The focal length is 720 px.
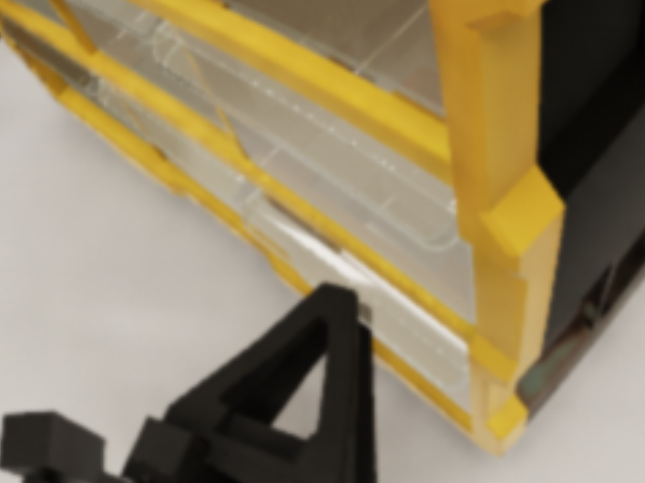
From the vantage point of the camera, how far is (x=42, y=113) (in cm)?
51.1

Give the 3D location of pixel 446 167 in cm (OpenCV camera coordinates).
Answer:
(2.7, -1.6, 15.4)

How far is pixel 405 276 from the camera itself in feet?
0.80

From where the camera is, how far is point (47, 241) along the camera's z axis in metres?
0.45

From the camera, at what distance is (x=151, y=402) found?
37.3cm

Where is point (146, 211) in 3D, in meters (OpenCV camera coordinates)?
(-0.109, -0.020, 0.439)

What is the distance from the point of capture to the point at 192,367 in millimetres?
378

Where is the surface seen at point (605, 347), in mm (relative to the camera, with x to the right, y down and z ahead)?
(140, 49, 336)

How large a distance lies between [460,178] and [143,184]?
1.124 feet

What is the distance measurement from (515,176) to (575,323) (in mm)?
167

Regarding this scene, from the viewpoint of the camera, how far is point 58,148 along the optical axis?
48.7 cm

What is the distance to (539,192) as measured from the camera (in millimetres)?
147

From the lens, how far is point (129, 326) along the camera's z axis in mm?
400

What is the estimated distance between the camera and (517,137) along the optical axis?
132mm
